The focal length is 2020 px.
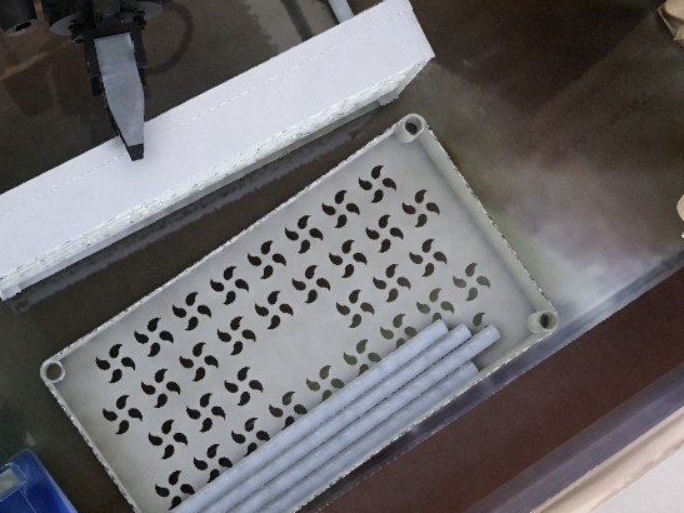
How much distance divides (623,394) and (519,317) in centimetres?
26.8

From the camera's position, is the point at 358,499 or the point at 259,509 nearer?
the point at 259,509

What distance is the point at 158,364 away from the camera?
5.151ft

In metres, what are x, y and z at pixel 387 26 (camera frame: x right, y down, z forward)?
(0.031, -0.161, 1.415)

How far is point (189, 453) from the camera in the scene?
1568 millimetres

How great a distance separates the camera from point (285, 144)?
1583 mm

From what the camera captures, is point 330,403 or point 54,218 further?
point 330,403

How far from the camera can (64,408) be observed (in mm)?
1518

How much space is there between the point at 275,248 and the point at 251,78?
0.717ft

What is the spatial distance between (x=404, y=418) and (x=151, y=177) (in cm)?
31.5

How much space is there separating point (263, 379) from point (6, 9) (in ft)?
1.215

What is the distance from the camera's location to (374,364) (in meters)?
1.589

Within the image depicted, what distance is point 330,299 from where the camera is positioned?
1.589m

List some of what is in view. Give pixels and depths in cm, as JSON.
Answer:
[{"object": "white shelf", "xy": [178, 158], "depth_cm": 139.3}, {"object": "bluish-grey pole", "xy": [340, 464], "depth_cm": 156.8}]

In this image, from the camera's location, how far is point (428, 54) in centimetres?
141.8

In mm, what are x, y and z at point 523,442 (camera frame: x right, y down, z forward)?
(163, 167, 1820)

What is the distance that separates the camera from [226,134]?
1.398 metres

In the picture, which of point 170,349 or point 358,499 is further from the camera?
point 358,499
